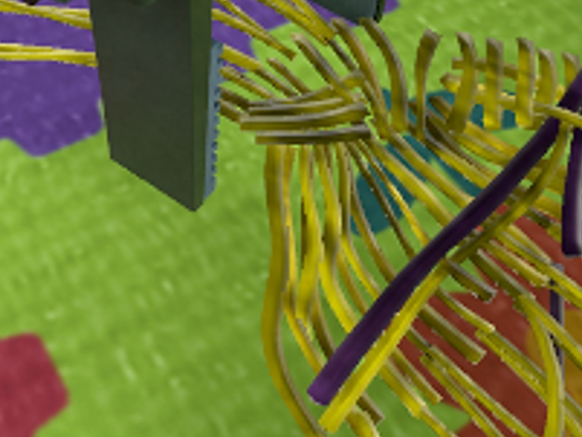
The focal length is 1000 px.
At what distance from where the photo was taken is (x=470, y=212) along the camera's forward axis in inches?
7.82

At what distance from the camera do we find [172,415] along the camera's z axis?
262 millimetres

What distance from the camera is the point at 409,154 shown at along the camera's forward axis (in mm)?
214

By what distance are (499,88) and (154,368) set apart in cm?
11.7

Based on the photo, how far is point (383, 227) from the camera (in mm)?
302

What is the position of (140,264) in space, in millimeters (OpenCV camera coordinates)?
(-45, 14, 291)

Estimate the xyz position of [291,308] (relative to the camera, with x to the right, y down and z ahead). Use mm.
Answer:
(0, 17, 191)

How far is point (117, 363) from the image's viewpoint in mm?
271

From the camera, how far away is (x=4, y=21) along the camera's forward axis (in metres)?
0.35

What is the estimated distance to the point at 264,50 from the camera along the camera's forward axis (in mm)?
348

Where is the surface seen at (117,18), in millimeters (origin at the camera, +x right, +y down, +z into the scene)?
(-31, -36, 175)

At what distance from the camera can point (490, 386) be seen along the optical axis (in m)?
0.27

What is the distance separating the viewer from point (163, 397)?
0.27 meters
